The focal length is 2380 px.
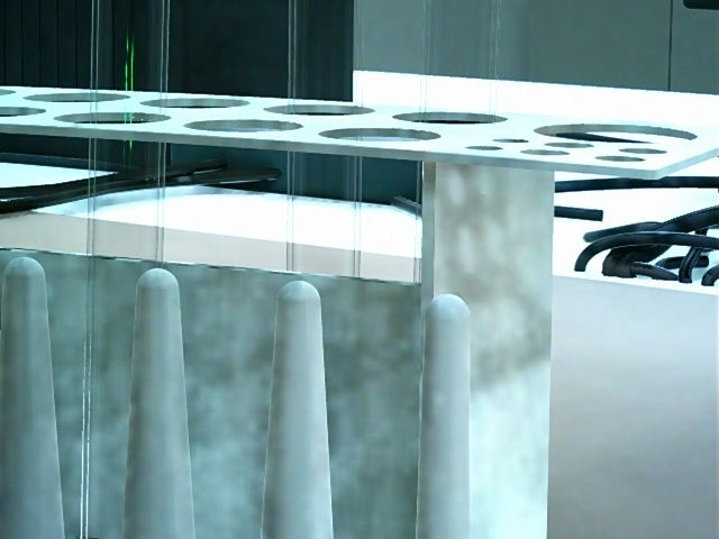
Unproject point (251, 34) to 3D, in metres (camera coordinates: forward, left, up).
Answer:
(1.189, 0.054, 0.117)

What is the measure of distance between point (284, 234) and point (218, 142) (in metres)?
0.545

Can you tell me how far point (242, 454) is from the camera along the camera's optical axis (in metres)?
0.491

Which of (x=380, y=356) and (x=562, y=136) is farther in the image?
(x=562, y=136)

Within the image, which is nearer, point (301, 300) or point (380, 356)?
point (301, 300)

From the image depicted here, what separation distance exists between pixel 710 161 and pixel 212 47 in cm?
27.7

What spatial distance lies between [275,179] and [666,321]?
349 mm

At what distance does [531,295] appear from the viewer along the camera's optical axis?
18.99 inches

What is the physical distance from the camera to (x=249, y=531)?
49.3cm

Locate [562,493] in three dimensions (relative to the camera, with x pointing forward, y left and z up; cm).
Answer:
(56.8, -4.8, -5.3)

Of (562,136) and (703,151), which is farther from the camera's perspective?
(562,136)

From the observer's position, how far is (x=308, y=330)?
0.421 metres

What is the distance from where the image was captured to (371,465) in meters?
0.479

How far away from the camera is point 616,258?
0.891 meters

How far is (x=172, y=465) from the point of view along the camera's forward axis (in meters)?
0.436

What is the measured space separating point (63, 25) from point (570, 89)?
56.2cm

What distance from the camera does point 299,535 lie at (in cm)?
42.4
